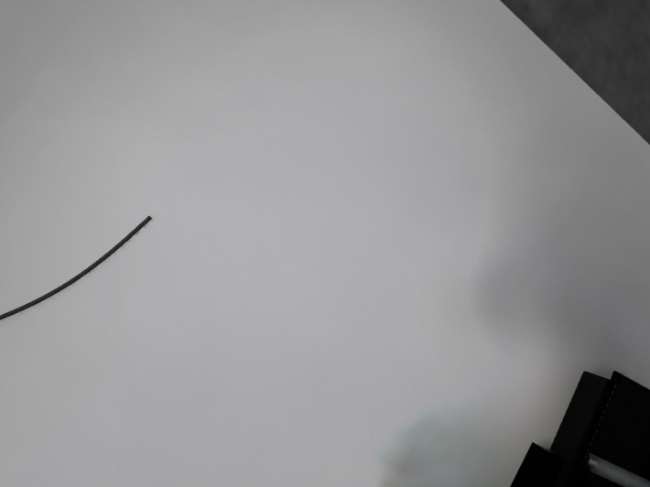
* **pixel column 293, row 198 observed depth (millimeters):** 547
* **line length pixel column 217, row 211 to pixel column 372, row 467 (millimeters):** 365
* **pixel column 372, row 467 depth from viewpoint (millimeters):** 582
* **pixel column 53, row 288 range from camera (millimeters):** 480
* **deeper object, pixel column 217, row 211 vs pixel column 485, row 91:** pixel column 485, row 91
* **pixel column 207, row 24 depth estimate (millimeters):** 518
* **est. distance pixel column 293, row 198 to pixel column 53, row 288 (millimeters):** 263
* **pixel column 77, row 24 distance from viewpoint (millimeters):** 483
